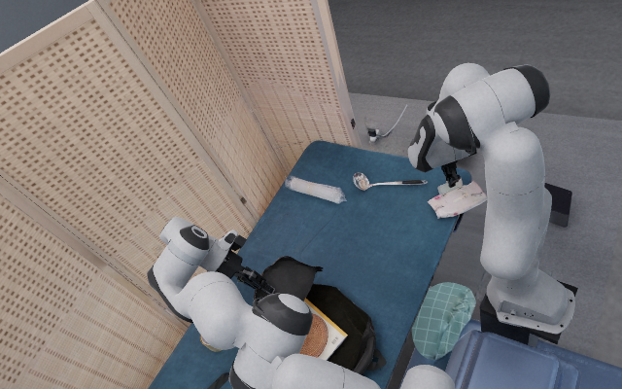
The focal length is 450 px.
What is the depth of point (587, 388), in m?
1.49
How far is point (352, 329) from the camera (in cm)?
137.2
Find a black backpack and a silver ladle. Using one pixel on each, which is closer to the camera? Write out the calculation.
Black backpack: pixel (358, 346), depth ≈ 133.6 cm
Silver ladle: pixel (361, 178), depth ≈ 174.0 cm
Comparison: 133.6 < 174.0
Answer: black backpack
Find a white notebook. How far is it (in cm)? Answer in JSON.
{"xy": [338, 339], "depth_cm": 136.5}
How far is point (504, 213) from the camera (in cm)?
94.0
